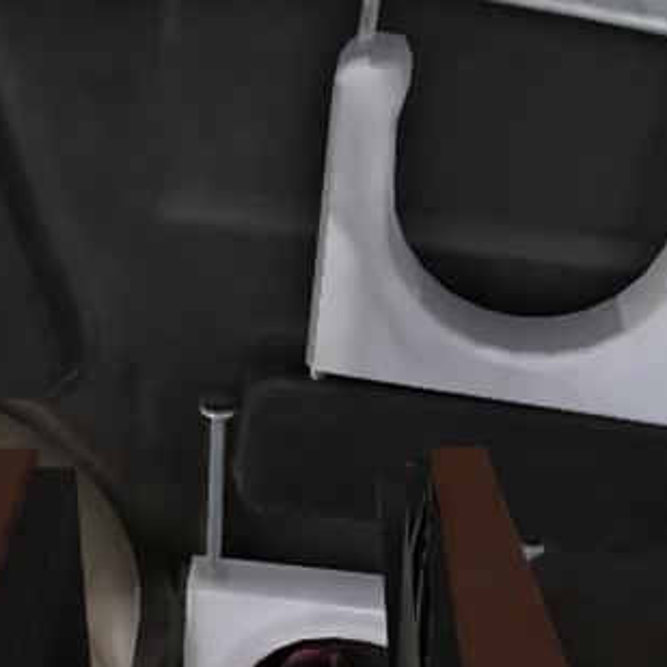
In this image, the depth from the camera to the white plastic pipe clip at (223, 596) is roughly 21.6 cm.
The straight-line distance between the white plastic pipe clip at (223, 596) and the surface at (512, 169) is 8.4 cm.
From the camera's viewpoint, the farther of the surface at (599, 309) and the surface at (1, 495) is the surface at (599, 309).
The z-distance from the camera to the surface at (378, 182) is 17.2 cm.
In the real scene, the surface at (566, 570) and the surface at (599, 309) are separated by 5.2 cm, point to point.
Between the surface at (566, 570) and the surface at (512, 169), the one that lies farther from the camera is the surface at (566, 570).
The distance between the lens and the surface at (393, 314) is 18.2 cm.
